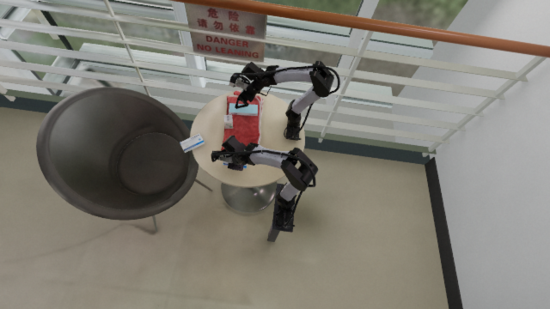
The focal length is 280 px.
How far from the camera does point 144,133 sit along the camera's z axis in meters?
1.797

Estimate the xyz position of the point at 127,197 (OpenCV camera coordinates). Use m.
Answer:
(-0.806, 0.237, 1.538)

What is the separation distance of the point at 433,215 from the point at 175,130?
199.9cm

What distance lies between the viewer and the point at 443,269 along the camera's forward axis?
6.498 feet

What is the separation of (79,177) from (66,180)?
91mm

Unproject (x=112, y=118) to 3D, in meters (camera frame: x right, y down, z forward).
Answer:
(-0.963, -0.211, 1.663)

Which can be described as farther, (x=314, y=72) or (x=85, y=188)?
(x=85, y=188)

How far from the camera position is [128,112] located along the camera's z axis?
5.636 ft

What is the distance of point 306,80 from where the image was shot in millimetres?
1193

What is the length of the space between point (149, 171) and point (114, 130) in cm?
33.4

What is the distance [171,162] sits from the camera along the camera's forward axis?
172.3cm

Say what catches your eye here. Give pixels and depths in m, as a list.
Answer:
- grey tub chair [98,127]: 1.604 m

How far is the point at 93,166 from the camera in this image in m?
1.532

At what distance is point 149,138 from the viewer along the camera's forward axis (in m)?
1.763

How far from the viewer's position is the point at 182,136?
1.833m

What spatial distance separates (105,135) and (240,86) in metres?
0.898

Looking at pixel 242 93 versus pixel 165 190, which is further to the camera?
pixel 165 190

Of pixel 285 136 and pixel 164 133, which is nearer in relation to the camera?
pixel 285 136
